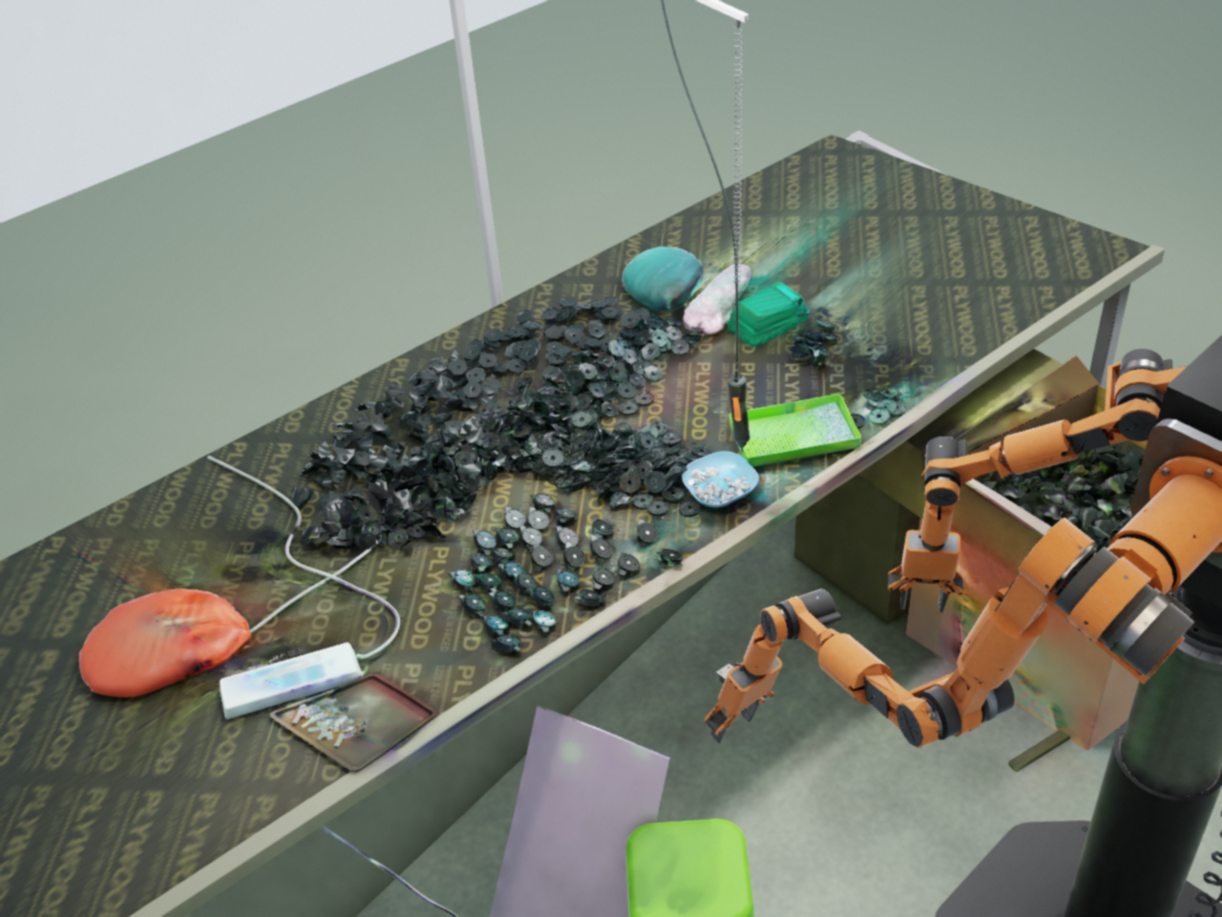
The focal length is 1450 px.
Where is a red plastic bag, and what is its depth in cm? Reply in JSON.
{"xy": [161, 649], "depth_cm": 265.9}
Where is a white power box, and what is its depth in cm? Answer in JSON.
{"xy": [240, 693], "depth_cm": 260.0}
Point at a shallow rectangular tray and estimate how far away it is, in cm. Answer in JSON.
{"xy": [395, 712], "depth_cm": 258.1}
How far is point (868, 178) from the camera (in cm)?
378.8
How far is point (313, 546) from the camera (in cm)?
290.3
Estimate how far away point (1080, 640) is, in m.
3.121
